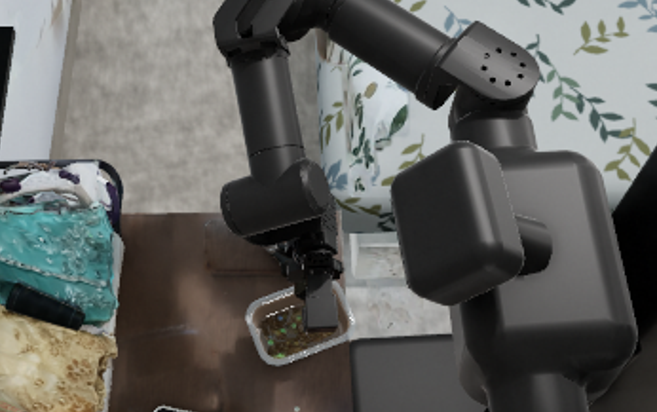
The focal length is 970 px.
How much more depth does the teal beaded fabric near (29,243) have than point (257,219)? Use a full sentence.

Taking point (257,219) as the reference, the teal beaded fabric near (29,243) is farther away by 0.32 m.

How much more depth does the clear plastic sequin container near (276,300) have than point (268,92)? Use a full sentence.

Taking point (268,92) as the reference, the clear plastic sequin container near (276,300) is farther away by 0.33 m.

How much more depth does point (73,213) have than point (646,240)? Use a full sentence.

Taking point (646,240) as the reference, point (73,213) is farther away by 0.48 m.

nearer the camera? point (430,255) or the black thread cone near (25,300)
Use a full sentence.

In the depth comparison of point (430,255) and the black thread cone near (25,300), the closer one is point (430,255).

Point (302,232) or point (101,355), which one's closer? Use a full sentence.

The nearer to the camera, of point (101,355) and point (302,232), is point (302,232).

